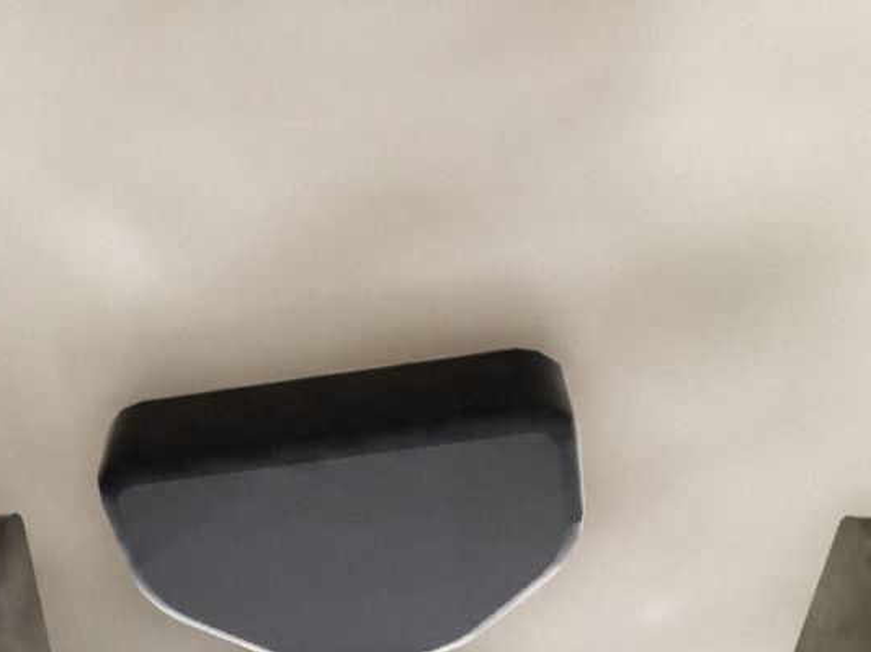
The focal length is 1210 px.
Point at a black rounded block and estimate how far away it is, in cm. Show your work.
Location: (350, 500)
Edge pixels: (121, 549), (583, 485)
Size in the image = sqrt((583 - 121)^2 + (549 - 485)^2) = 466 px
Actual size: about 3.9 cm
Distance from the camera = focal length * actual size / size in the image = 1210 * 3.9 / 466 = 10.1 cm
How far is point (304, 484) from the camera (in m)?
0.098
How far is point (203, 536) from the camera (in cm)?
10.2
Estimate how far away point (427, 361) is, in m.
0.102
